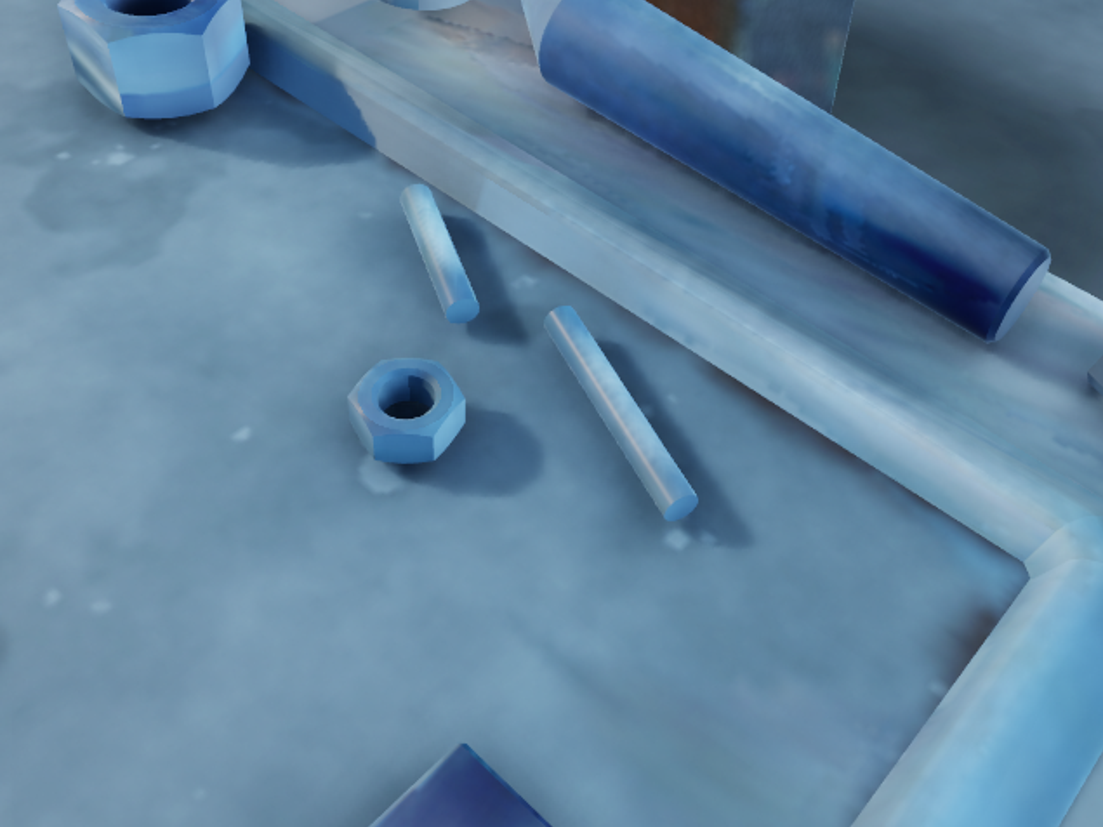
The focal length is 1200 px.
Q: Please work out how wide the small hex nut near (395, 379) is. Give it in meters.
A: 0.015 m
